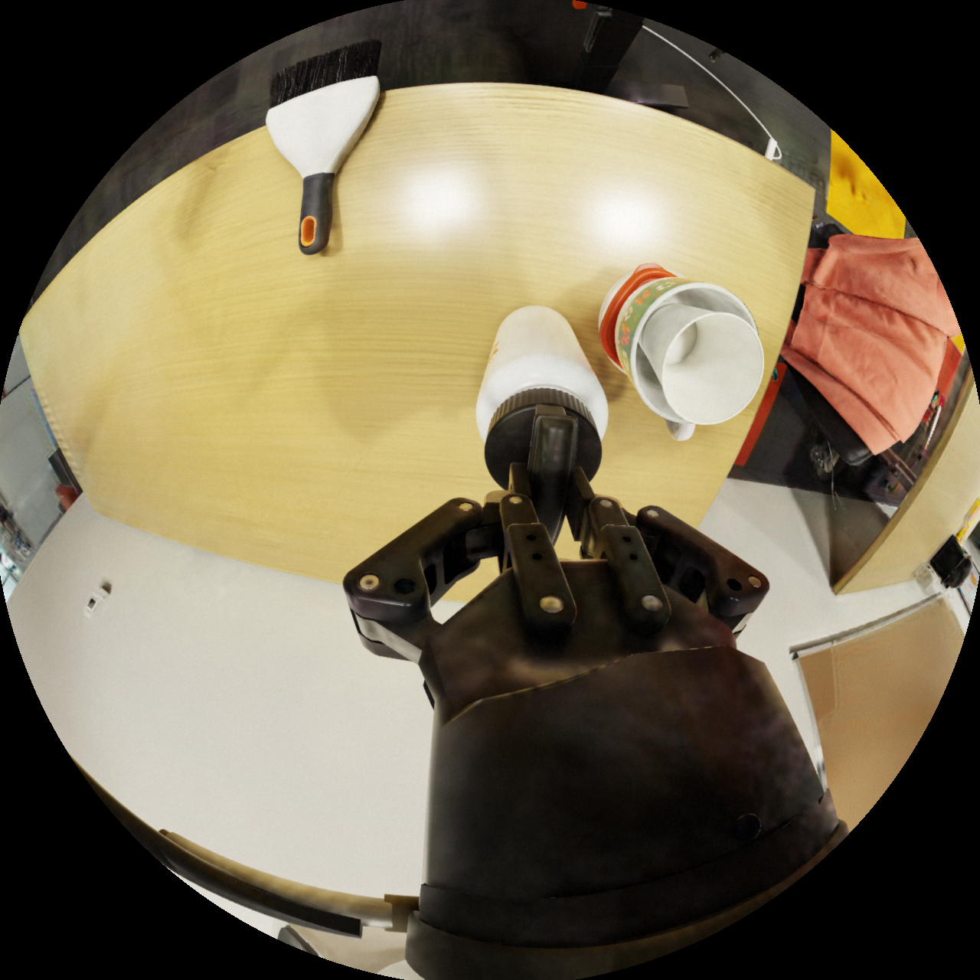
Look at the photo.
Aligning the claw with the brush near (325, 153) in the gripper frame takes 212 millimetres to the left and 306 millimetres up.
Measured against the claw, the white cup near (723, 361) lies right.
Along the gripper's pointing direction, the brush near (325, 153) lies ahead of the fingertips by 205 millimetres.
